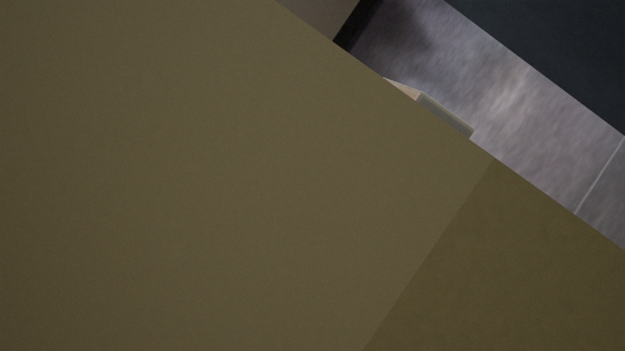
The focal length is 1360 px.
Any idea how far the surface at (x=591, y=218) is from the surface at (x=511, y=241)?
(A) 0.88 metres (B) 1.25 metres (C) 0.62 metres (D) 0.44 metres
(B)
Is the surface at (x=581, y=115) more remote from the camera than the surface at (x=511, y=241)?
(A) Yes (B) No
(A)
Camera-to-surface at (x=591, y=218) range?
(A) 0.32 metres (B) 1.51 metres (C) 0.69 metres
(B)
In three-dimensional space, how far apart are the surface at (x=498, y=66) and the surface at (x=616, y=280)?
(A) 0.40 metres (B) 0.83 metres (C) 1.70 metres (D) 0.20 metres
(C)
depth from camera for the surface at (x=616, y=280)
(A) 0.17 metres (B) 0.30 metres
(B)
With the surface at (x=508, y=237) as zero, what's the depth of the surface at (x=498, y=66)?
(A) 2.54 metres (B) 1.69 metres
(B)
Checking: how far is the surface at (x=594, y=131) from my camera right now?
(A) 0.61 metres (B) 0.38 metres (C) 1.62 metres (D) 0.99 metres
(C)
